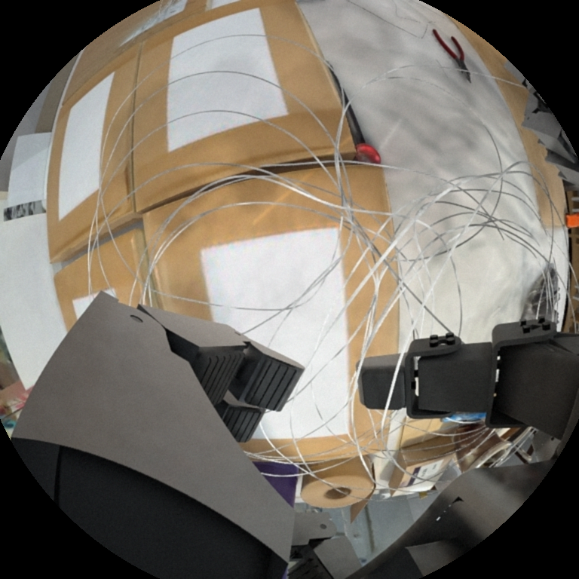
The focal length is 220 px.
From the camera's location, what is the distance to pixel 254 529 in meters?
0.008

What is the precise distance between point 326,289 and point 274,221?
0.240 feet

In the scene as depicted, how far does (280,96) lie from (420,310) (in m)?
0.22

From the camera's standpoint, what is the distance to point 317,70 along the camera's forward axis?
14.0 cm

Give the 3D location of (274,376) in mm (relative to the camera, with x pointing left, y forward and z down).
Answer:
(6, 80, 34)

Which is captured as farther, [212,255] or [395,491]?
[395,491]

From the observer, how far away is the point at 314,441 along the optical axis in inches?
8.72

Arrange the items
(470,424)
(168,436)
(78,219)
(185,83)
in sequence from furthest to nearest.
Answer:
1. (470,424)
2. (78,219)
3. (185,83)
4. (168,436)

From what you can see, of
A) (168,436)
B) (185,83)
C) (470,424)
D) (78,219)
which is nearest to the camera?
(168,436)

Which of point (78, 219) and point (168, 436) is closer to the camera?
point (168, 436)

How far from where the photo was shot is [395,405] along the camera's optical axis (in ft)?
0.24

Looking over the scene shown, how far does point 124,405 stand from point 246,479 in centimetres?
1.3

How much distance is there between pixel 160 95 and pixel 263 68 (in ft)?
0.41

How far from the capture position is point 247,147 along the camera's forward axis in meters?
0.16

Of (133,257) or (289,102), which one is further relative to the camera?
(133,257)

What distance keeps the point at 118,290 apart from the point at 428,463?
50.4 centimetres

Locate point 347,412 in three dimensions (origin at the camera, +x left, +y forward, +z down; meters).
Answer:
(-0.065, 0.210, 0.137)

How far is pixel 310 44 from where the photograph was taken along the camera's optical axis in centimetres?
13.0

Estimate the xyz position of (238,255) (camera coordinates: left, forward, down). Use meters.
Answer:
(0.044, 0.185, -0.029)

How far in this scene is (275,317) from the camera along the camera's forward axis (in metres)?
0.20

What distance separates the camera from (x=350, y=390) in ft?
0.67

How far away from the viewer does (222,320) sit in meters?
0.20

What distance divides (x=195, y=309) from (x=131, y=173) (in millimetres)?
175
